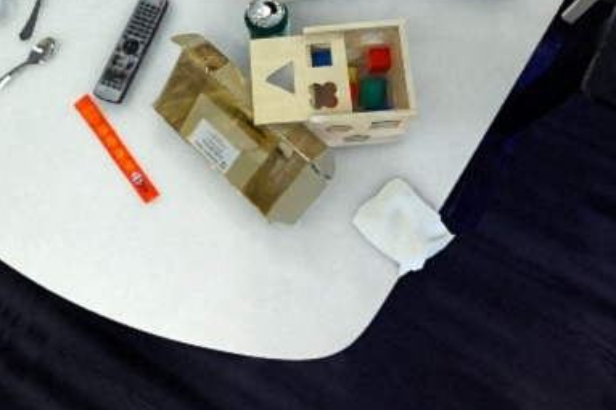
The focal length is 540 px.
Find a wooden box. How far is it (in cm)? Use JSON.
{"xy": [346, 129], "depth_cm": 77.1}
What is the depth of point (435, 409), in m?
1.414
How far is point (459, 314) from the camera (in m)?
1.463
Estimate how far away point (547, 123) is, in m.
1.560
